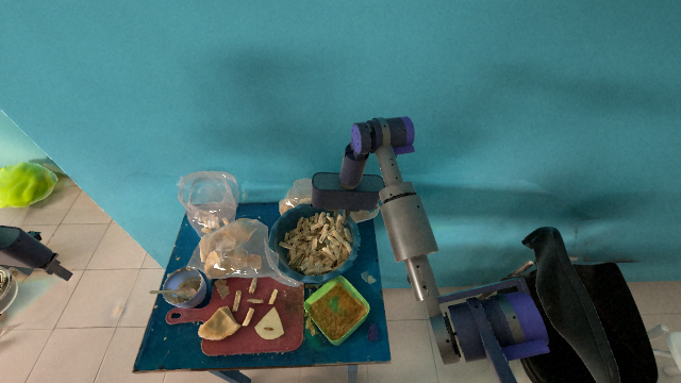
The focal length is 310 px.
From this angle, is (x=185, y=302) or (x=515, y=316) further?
(x=185, y=302)

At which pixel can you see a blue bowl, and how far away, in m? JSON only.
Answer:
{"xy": [292, 219], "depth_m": 0.898}

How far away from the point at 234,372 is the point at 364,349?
2.242ft

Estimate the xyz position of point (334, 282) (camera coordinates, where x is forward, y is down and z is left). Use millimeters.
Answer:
(810, 236, 15)

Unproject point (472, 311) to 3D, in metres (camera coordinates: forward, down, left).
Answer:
(0.438, 0.168, -0.186)

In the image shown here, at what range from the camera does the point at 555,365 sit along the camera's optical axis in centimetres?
99.4

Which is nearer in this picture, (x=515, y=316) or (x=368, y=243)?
(x=515, y=316)

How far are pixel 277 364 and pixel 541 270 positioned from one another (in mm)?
795

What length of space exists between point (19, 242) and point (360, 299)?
27.26 inches

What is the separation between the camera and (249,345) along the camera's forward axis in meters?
0.749

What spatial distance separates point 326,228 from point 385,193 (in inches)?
14.37

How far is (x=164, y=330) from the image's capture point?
78.0 cm

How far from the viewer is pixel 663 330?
1075 mm

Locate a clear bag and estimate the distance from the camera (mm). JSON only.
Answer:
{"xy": [214, 193], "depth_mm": 948}

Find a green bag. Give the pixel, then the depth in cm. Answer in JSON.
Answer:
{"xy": [23, 192], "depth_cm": 170.8}

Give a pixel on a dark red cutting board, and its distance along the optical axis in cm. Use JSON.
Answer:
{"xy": [245, 343], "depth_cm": 75.2}

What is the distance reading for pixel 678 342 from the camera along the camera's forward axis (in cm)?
103.1

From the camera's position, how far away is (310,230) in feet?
2.846

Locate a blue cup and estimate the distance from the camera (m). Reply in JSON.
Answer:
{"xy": [195, 300], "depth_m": 0.776}

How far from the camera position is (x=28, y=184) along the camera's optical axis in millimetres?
1746

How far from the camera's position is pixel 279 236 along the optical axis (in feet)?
2.834

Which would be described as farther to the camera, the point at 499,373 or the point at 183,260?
the point at 183,260
